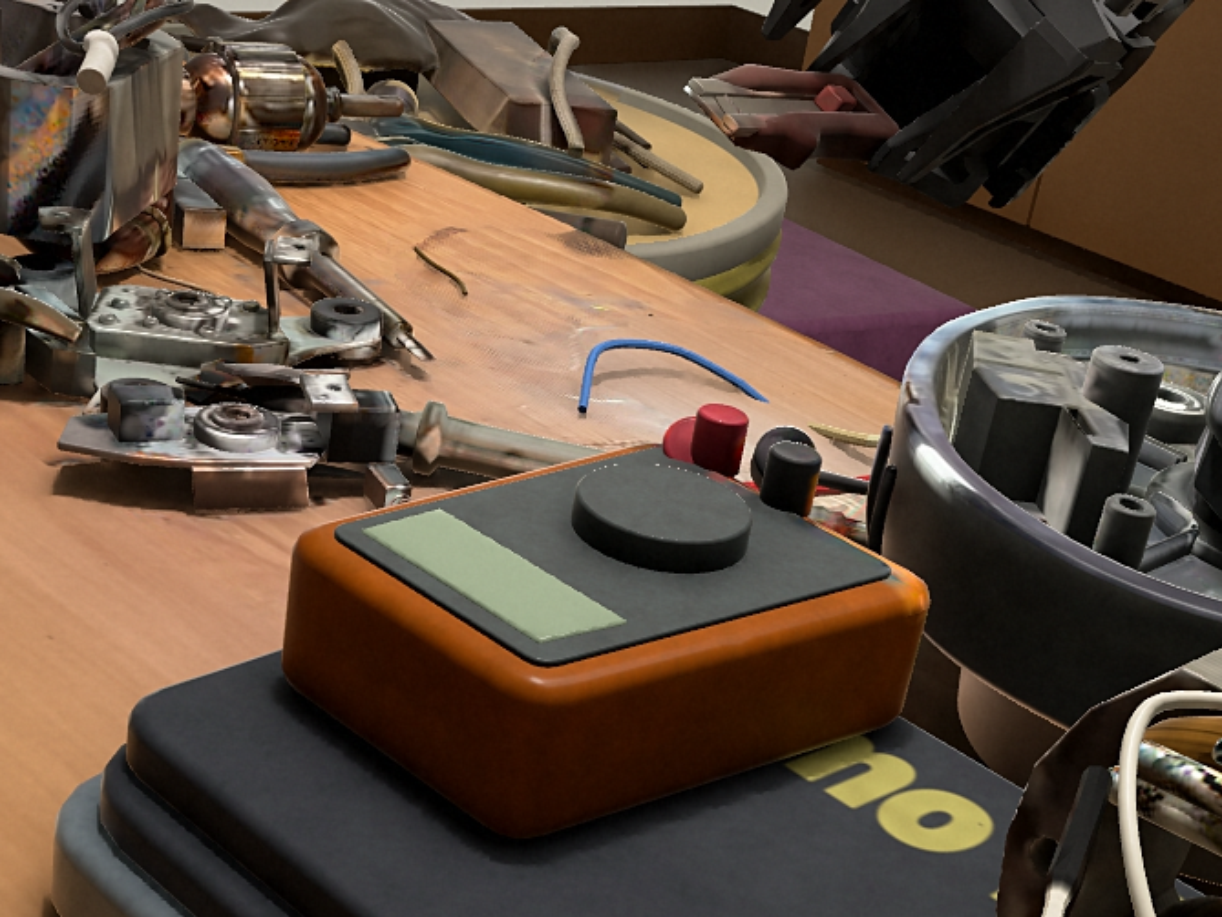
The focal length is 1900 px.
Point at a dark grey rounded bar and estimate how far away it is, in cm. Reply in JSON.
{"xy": [388, 158], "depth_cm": 60.7}
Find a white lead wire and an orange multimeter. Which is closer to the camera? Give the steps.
White lead wire: at (1060, 870), depth: about 17.2 cm
Orange multimeter: at (572, 585), depth: about 25.9 cm
Comparison: 17.2 < 25.9
Closer to the camera: white lead wire
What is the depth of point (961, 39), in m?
0.71
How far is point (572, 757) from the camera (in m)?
0.24
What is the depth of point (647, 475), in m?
0.28
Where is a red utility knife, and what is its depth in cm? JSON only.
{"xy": [804, 130], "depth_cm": 59.5}
